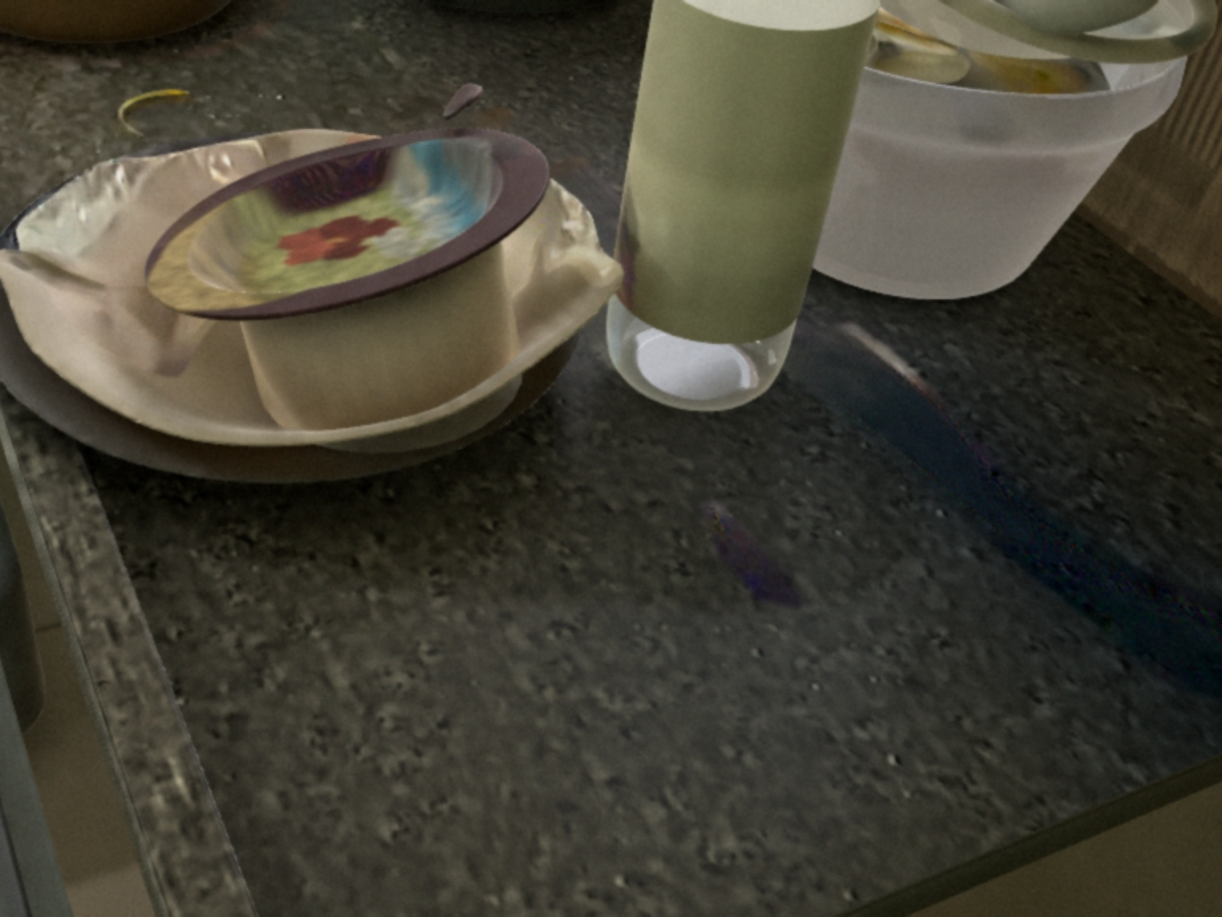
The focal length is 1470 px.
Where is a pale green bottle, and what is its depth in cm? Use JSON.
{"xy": [721, 166], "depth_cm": 53.4}
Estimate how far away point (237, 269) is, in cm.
58.8
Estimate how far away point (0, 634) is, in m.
1.359
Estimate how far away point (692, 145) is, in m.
0.535
